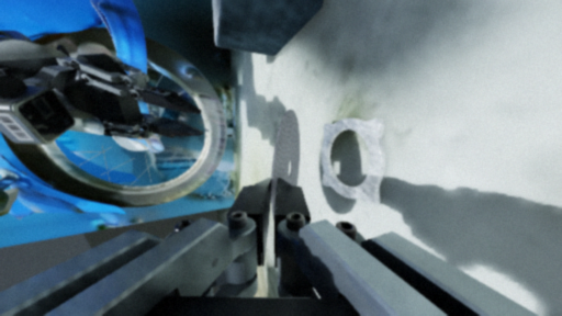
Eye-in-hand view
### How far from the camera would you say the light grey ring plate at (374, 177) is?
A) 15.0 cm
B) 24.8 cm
A

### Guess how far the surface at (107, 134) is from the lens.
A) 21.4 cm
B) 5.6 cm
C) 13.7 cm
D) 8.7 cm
A

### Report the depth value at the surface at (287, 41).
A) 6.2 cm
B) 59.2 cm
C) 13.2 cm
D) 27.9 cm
D

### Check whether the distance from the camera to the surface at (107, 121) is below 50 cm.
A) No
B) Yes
B

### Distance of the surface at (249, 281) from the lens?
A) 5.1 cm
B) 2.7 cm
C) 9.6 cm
A

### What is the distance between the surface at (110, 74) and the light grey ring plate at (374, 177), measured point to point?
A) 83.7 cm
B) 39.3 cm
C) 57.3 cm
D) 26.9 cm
D

